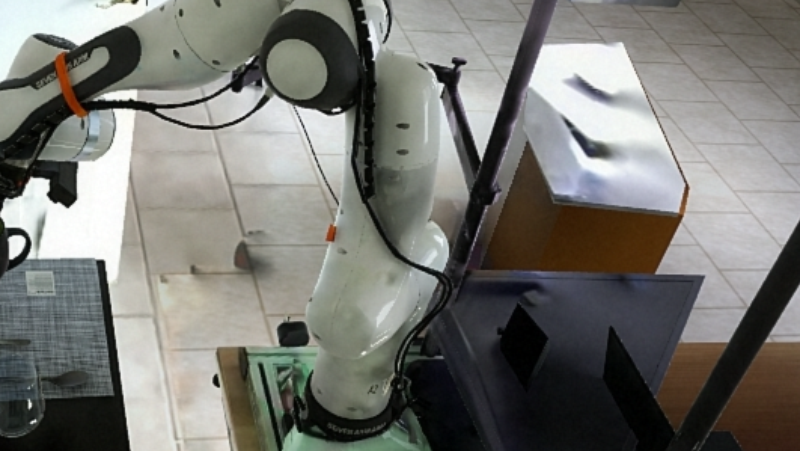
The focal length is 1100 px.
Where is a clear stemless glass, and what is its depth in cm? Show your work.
Pixel: (20, 408)
Edge pixels: (12, 354), (12, 437)
Size in pixels = 437 - 354 = 83 px
True size ≈ 11.6 cm
Distance from the camera = focal length · true size / size in pixels = 1100 · 11.6 / 83 = 153.7 cm
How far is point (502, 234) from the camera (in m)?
3.123
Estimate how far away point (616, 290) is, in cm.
186.5
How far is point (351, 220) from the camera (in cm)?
129.0
